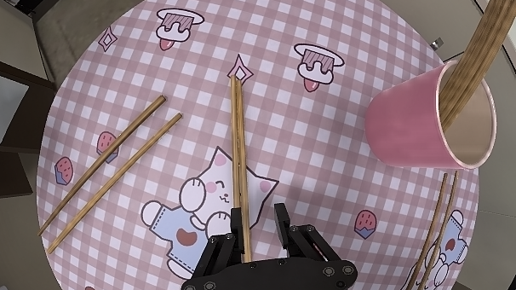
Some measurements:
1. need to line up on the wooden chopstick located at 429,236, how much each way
right: 21.5 centimeters / down: 8.0 centimeters
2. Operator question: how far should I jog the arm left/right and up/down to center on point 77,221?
left: 19.1 centimeters / down: 5.1 centimeters
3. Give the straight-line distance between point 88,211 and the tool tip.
around 18.8 centimeters
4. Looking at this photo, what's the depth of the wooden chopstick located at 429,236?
around 23.1 centimeters
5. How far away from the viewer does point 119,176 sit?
around 23.0 centimeters
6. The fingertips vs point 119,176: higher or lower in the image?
lower
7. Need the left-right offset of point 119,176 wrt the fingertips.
left: 13.2 centimeters
